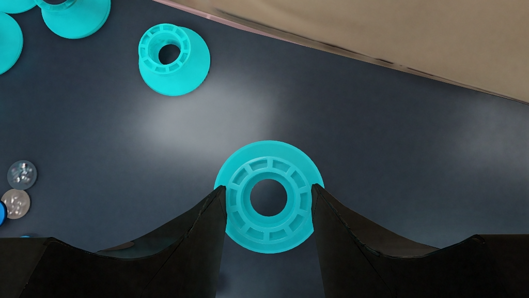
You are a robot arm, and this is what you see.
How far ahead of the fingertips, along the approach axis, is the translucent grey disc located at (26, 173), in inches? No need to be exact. Approx. 3 in.
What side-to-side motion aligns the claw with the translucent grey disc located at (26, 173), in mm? It's 205 mm left.
